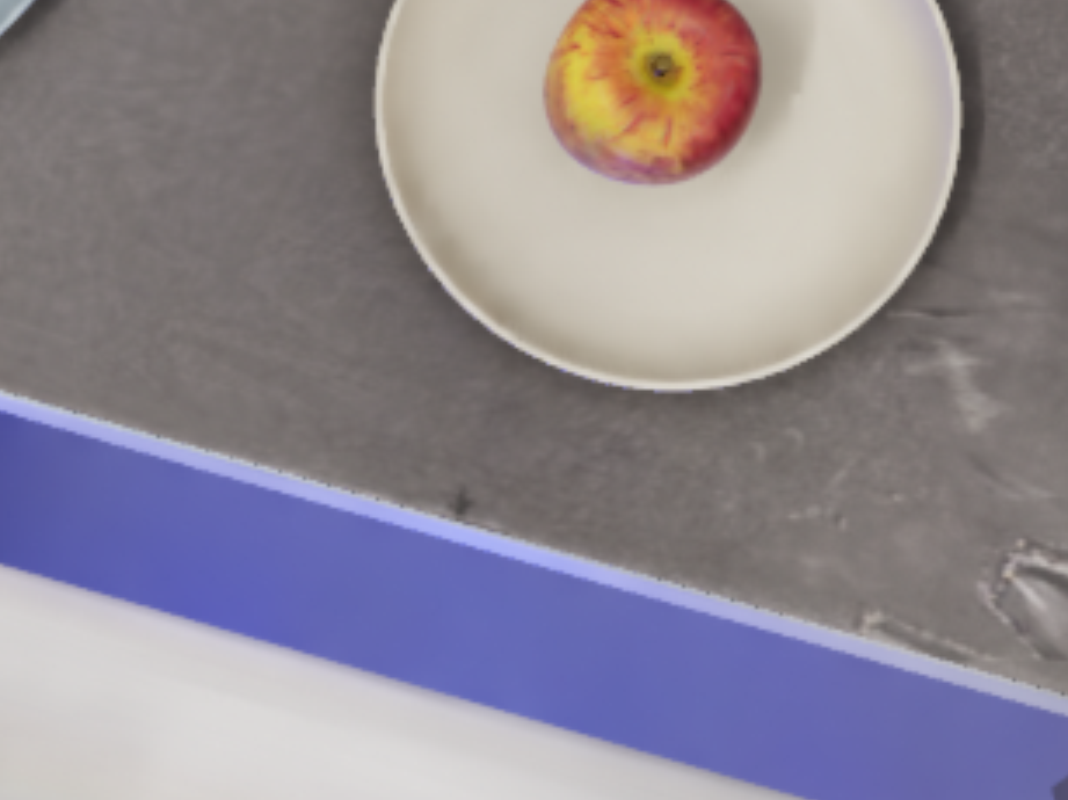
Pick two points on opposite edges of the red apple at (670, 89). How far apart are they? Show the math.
True size ≈ 6.8 cm
Edge pixels: (560, 35), (747, 128)
Size in pixels = √((747 - 560)² + (128 - 35)²) = 209 px
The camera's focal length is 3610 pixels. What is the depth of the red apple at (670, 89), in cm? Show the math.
Distance = focal length × true size / size in pixels = 3610 × 6.8 / 209 = 117.5 cm
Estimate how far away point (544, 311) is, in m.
1.20
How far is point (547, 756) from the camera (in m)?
1.16
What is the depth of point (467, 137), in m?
1.22
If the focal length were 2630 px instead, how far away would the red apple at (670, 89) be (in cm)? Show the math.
Distance = focal length × true size / size in pixels = 2630 × 6.8 / 209 = 85.6 cm
